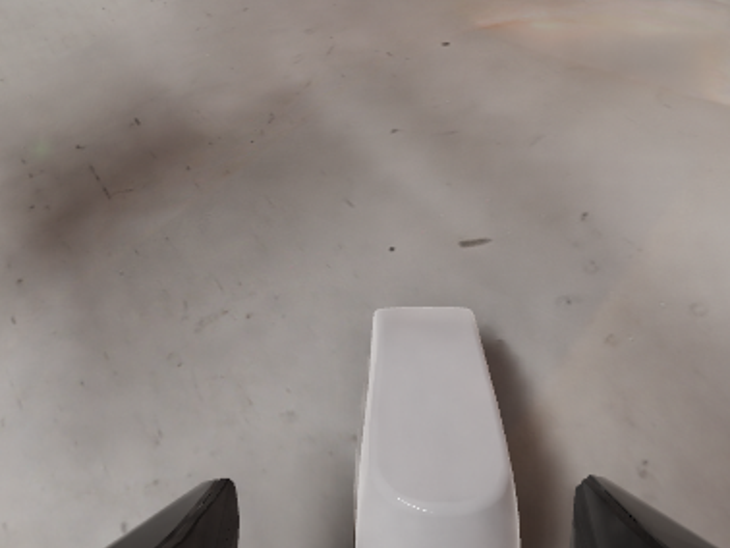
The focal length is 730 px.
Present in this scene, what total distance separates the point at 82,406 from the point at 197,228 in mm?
56

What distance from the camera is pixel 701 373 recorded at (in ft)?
0.530

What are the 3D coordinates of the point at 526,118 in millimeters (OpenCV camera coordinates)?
(50, -49, 226)

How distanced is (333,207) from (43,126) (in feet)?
0.319

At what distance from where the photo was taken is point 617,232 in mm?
192

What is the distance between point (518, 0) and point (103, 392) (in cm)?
20.8

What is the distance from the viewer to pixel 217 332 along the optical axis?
0.564 feet

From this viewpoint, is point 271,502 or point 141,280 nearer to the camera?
point 271,502

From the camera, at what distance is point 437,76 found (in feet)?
0.793

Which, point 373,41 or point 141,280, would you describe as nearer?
point 141,280

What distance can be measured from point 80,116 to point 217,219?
6.7 cm

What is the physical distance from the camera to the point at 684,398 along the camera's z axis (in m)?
0.157

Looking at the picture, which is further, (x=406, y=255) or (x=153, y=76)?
(x=153, y=76)

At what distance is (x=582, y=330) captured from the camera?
17.0cm

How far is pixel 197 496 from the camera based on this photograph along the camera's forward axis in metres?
0.092

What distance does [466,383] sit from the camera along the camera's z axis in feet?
0.407

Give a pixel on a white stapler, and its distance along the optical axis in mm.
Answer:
[420,525], 105 mm

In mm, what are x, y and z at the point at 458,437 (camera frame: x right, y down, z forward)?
(15, 26, 115)
